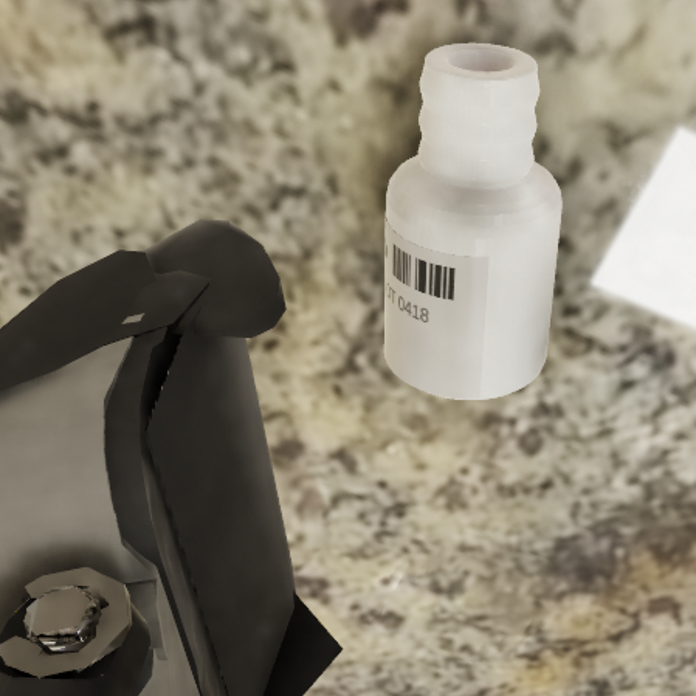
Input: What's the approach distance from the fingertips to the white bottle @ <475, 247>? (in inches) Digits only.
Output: 2
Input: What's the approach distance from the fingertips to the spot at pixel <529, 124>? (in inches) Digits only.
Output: 3
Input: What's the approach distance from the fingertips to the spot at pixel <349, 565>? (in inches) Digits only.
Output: 3
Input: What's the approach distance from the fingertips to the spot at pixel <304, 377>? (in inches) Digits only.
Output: 3
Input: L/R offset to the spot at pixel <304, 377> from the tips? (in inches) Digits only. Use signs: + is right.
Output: -2
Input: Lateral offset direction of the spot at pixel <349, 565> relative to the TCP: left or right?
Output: left
